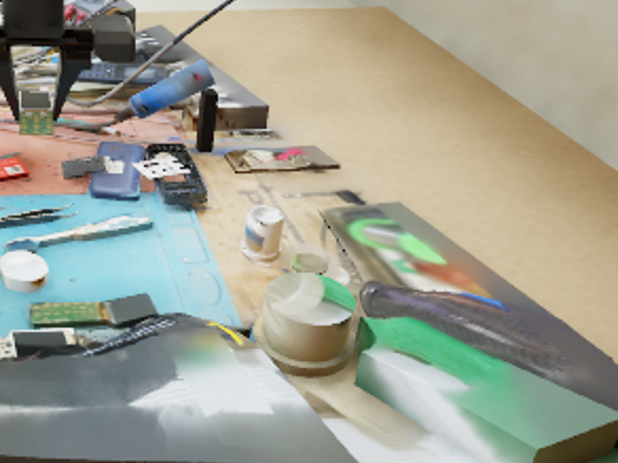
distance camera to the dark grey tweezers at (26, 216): 32.0 inches.
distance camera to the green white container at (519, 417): 25.2 inches.
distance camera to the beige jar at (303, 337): 26.9 inches.
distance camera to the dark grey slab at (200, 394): 24.3 inches.
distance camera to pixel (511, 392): 26.1 inches.
